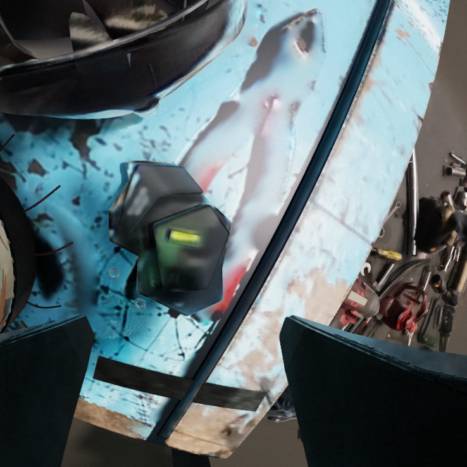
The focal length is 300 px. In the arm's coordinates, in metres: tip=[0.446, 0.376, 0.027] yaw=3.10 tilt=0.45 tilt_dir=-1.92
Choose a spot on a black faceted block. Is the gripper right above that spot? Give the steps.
Black faceted block: at (185, 268)
Spot straight below the gripper: (172, 265)
Error right in the picture ≈ 0.006 m
Error up in the picture ≈ -0.002 m
Picture right, in the arm's axes = (cos(yaw), sin(yaw)) = (cos(3.10), sin(3.10)) = (-0.999, 0.042)
Picture up, in the arm's axes = (-sin(yaw), cos(yaw)) = (-0.042, -0.999)
Move = error right × picture right + error up × picture up = 0.006 × (-0.999, 0.042) + (-0.002) × (-0.042, -0.999) = (-0.006, 0.002) m
Target = tip + move = (0.446, 0.376) + (-0.006, 0.002) = (0.440, 0.378) m
Distance to move = √((-0.006)² + 0.002²) = 0.006 m
Lined up (within 0.02 m)? 0.006 < 0.02, so yes
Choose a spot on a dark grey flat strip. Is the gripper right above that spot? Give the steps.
Dark grey flat strip: at (146, 376)
Spot straight below the gripper: (172, 265)
Error right in the picture ≈ -0.018 m
Error up in the picture ≈ -0.078 m
Picture right, in the arm's axes = (cos(yaw), sin(yaw)) = (cos(3.10), sin(3.10)) = (-0.999, 0.042)
Picture up, in the arm's axes = (-sin(yaw), cos(yaw)) = (-0.042, -0.999)
Move = error right × picture right + error up × picture up = -0.018 × (-0.999, 0.042) + (-0.078) × (-0.042, -0.999) = (0.021, 0.077) m
Target = tip + move = (0.446, 0.376) + (0.021, 0.077) = (0.467, 0.453) m
Distance to move = √(0.021² + 0.077²) = 0.080 m
Lined up (within 0.02 m)? 0.080 ≥ 0.02, so no
